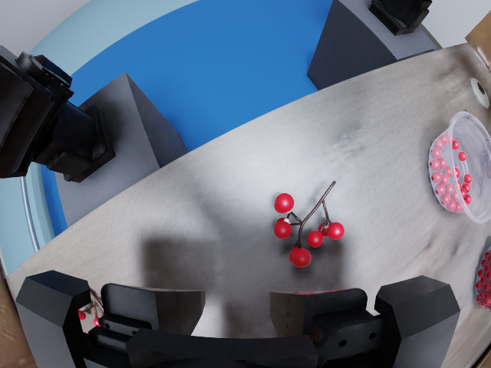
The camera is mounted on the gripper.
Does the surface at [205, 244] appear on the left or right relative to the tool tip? To grasp the surface at [205, 244], the jaws have to slide left.
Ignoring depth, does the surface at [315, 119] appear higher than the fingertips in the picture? Yes.
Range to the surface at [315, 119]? The depth of the surface at [315, 119] is 19.0 centimeters.
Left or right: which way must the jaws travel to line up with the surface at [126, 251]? With the gripper as reference, the surface at [126, 251] sits to the left.
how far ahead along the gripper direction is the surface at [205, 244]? The remaining forward travel before the fingers are even with the surface at [205, 244] is 3.3 centimeters.
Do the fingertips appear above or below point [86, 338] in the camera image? In the camera image, the fingertips are above point [86, 338].
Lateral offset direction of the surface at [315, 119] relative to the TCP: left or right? Relative to the end effector, the surface at [315, 119] falls on the right.
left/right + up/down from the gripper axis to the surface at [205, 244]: Aligning the claw with the surface at [205, 244] in the end effector's frame takes 2.8 centimeters to the left and 3.3 centimeters up.
